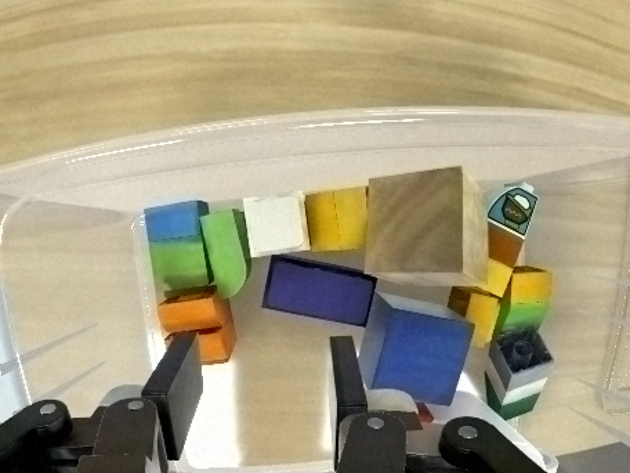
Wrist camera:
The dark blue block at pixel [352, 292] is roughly 3.2 centimetres across.
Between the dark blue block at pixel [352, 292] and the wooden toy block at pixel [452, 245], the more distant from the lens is the dark blue block.
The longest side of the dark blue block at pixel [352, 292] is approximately 6.3 centimetres.
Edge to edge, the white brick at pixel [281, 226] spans 3.2 centimetres.
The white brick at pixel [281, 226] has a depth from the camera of 21.4 centimetres.
